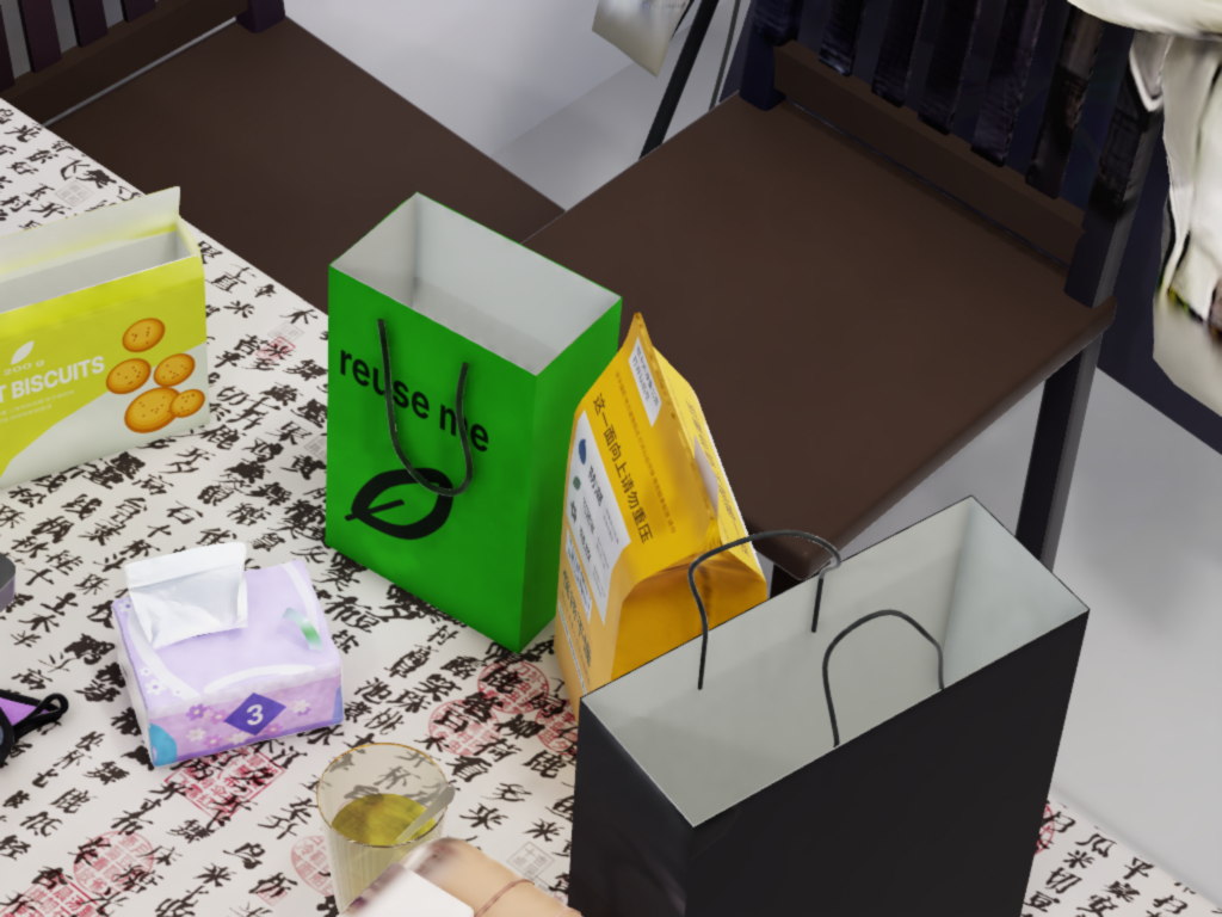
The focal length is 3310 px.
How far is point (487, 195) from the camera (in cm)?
293.4
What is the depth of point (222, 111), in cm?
299.5
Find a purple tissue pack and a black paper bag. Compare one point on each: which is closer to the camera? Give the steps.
Purple tissue pack: pixel (183, 642), depth ~ 209.8 cm
Black paper bag: pixel (802, 699), depth ~ 190.2 cm
Compare the depths: 190.2 < 209.8
Answer: black paper bag
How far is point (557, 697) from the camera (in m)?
2.156
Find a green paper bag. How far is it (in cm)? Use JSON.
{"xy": [483, 474], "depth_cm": 208.8}
